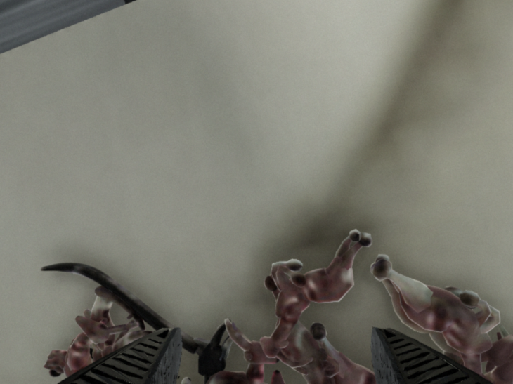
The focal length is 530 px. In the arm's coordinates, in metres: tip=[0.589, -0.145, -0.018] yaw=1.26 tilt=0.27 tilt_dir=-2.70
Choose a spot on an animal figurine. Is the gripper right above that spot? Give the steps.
Animal figurine: at (286, 309)
Spot straight below the gripper: (289, 300)
Offset right in the picture ≈ -0.002 m
Offset up in the picture ≈ -0.004 m
Picture right, in the arm's axes = (cos(yaw), sin(yaw)) = (cos(1.26), sin(1.26)) = (0.306, 0.952)
Picture up, in the arm's axes = (-sin(yaw), cos(yaw)) = (-0.952, 0.306)
Move = offset right × picture right + offset up × picture up = -0.002 × (0.306, 0.952) + (-0.004) × (-0.952, 0.306) = (0.003, -0.003) m
New position = tip + move = (0.589, -0.145) + (0.003, -0.003) = (0.592, -0.148) m
Length of the move = √(0.003² + (-0.003)²) = 0.004 m
Lined up (within 0.02 m)? 0.004 < 0.02, so yes
